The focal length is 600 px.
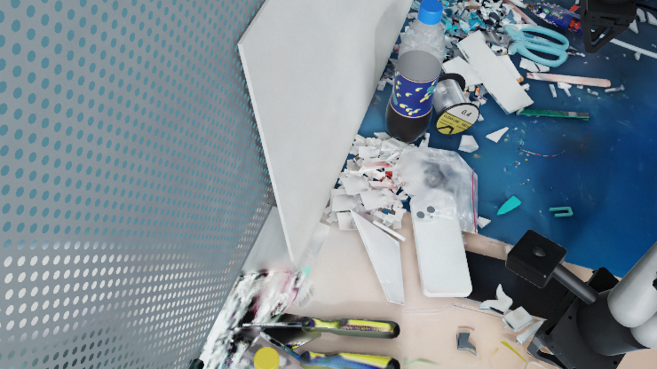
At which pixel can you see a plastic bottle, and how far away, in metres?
[407,108], 0.838 metres

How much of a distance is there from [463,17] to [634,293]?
65.0cm

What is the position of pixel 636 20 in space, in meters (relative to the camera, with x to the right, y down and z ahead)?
(0.553, -0.294, 1.084)

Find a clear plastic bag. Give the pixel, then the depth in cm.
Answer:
(431, 183), 83.9 cm

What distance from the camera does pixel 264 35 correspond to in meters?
0.56

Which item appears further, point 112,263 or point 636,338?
point 636,338

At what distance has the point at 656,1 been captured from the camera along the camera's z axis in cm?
111.8

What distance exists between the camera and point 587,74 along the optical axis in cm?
100.2

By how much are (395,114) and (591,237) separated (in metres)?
0.32

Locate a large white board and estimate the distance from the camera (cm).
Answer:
(284, 54), 61.2 cm

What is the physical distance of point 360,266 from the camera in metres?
0.79

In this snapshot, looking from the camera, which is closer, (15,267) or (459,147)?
(15,267)

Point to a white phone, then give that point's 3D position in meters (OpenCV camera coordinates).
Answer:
(438, 227), at (0.145, 0.057, 0.798)

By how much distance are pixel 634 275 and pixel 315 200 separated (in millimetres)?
395

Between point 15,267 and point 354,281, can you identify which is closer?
point 15,267

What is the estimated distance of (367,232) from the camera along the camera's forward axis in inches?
30.56

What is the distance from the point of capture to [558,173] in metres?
0.88

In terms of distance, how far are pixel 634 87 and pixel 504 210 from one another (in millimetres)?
357

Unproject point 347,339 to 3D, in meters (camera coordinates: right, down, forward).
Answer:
(0.023, 0.187, 0.730)

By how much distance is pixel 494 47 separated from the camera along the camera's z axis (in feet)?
3.28

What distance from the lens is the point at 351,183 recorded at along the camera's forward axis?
840 millimetres
